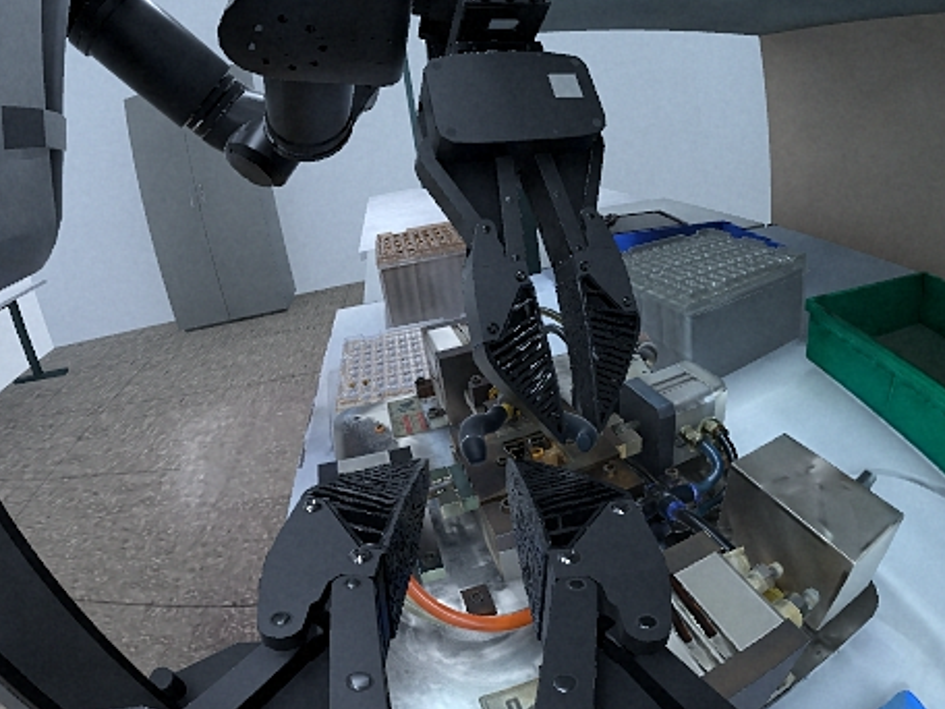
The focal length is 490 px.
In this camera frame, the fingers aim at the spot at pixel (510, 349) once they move up.
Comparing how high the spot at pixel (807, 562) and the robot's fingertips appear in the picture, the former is lower.
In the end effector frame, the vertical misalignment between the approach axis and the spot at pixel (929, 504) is 5.0 inches down.
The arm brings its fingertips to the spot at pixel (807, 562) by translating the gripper 7.1 inches right, 3.4 inches down and 0.9 inches forward.
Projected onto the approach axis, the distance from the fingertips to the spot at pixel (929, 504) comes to 3.3 inches.
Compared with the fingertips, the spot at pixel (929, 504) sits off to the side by 15.2 inches right.
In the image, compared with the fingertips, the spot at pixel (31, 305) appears higher.
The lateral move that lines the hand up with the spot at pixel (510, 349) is 0.7 inches right.
